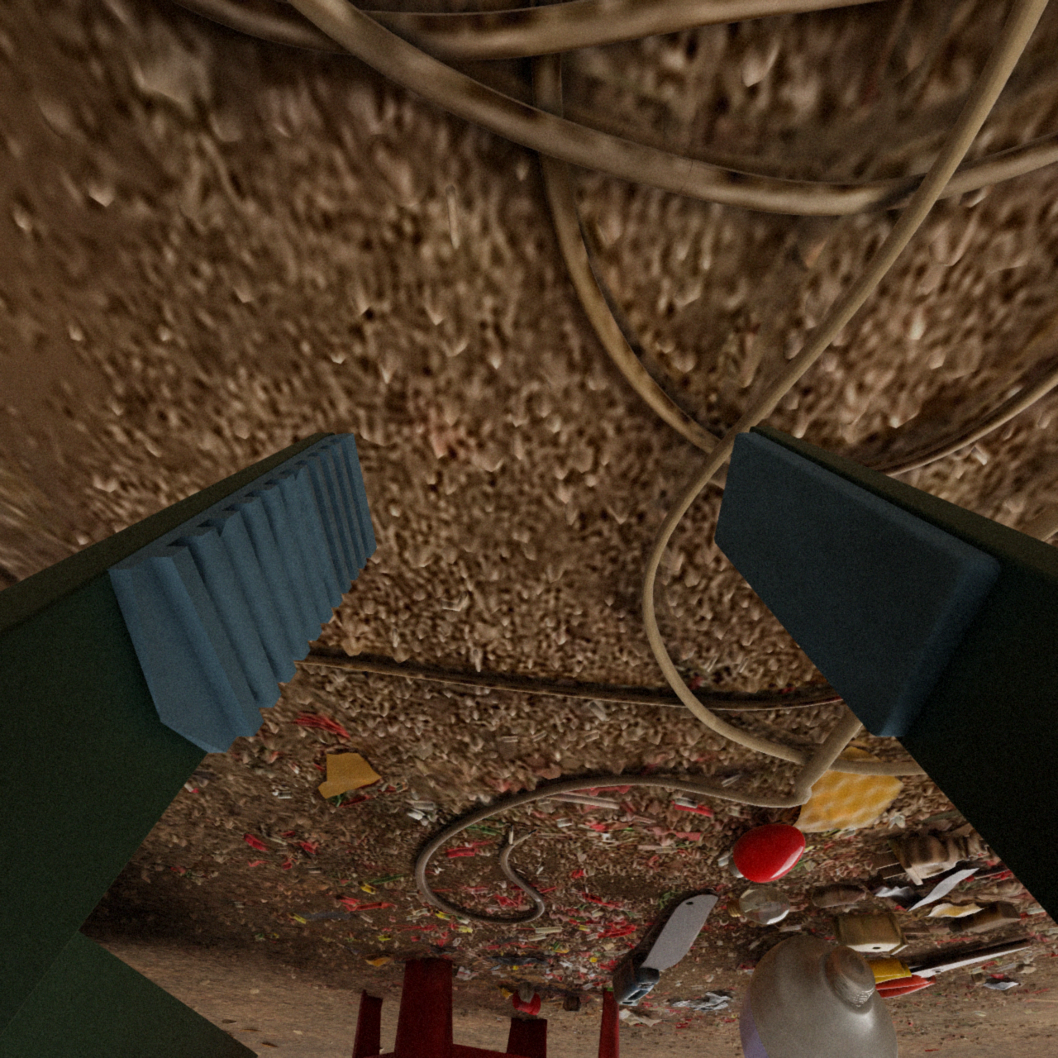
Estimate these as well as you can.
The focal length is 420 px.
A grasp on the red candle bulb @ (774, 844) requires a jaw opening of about 3.1 cm.
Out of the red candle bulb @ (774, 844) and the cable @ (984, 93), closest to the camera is the cable.
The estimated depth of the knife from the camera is 36.2 cm.
